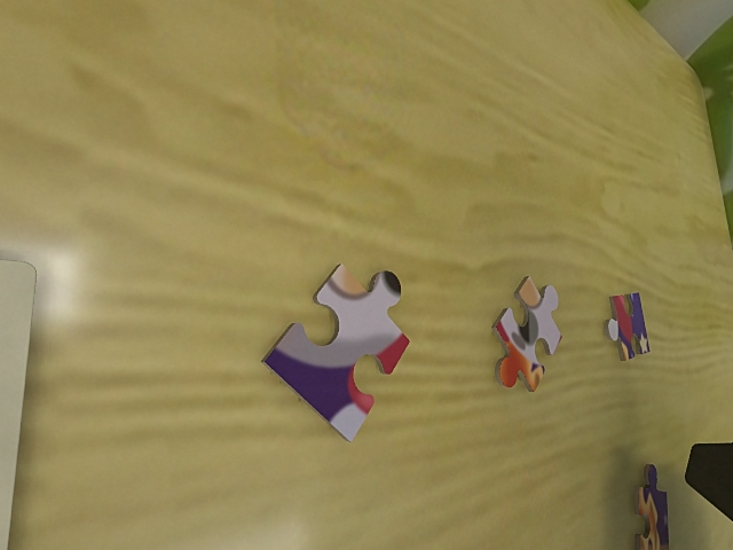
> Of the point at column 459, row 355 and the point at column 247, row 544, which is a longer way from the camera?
the point at column 459, row 355
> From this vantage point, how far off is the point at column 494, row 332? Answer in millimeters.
approx. 147 mm
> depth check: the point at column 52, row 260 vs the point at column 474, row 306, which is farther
the point at column 474, row 306
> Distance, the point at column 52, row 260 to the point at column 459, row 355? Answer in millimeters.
approx. 106 mm
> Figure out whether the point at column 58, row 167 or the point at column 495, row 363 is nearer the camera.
the point at column 58, row 167
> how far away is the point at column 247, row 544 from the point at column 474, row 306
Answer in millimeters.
approx. 92 mm
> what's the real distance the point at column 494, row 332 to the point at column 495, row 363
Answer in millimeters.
approx. 10 mm
